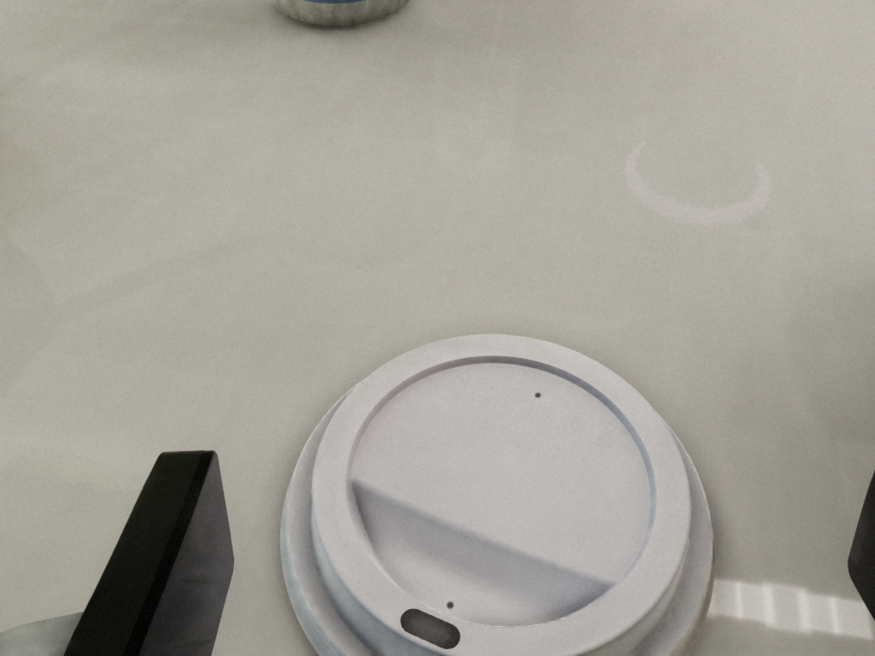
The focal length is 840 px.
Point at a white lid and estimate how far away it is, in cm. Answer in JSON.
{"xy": [564, 534], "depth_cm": 16.3}
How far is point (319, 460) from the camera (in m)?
0.171
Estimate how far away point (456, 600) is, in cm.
16.1
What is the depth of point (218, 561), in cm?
10.8
